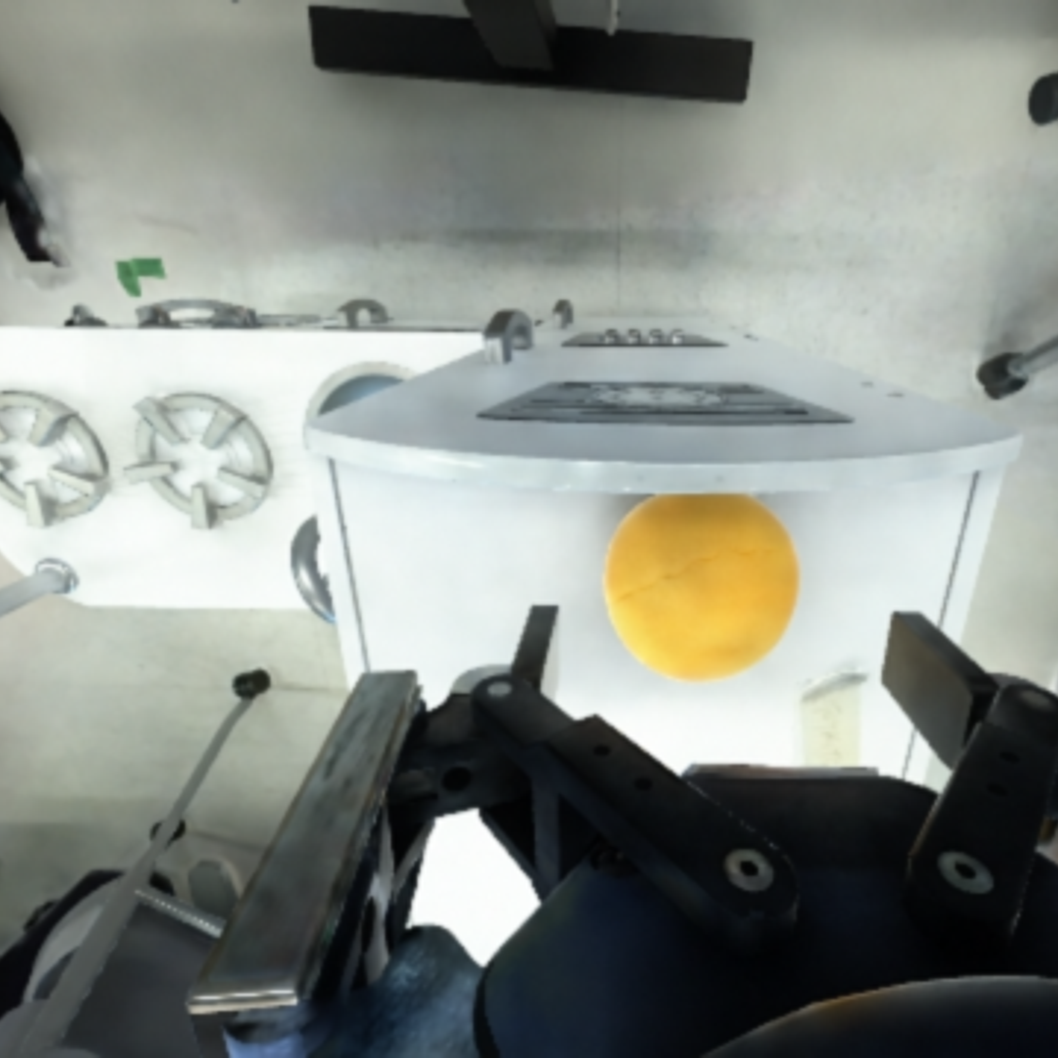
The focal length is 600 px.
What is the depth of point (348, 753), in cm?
9.0
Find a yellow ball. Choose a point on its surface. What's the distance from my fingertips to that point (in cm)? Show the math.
Where the fingertips would meet: pixel (717, 621), depth ≈ 17.2 cm
Yellow ball: pixel (692, 577), depth ≈ 17.5 cm
Ahead = object depth - fingertip depth = 17.5 - 17.2 = 0.3 cm
Right of the fingertips ≈ -0.6 cm
Down from the fingertips ≈ -1.2 cm
Straight-line distance = √(ahead² + right² + down²) = √(0.3² + (-0.6)² + (-1.2)²) = 1.4 cm
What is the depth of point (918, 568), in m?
0.24
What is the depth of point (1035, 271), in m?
0.95
